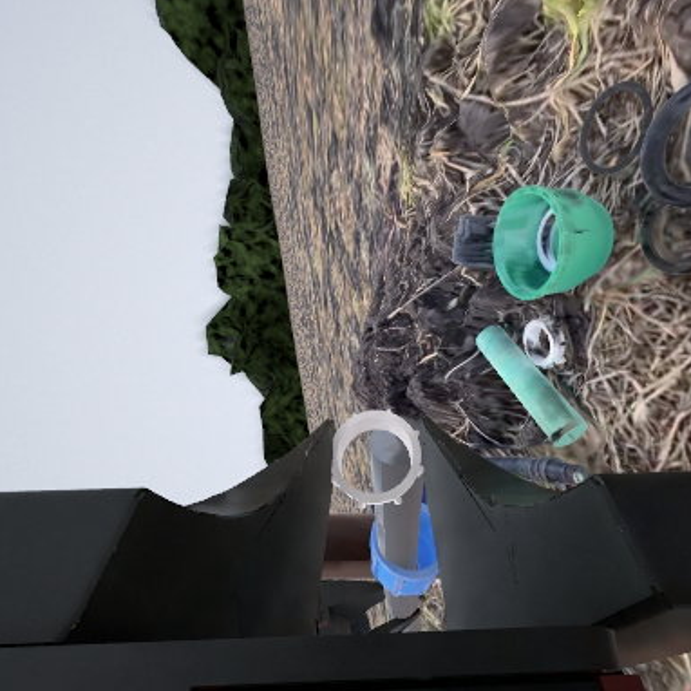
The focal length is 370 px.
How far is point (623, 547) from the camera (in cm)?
3.0
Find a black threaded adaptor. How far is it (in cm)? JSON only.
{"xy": [471, 241], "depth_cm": 27.3}
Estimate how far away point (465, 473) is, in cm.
8.5
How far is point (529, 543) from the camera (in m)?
0.05
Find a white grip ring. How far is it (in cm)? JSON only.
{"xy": [398, 427], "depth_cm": 14.4}
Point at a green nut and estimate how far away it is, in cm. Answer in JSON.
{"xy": [581, 239], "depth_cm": 20.4}
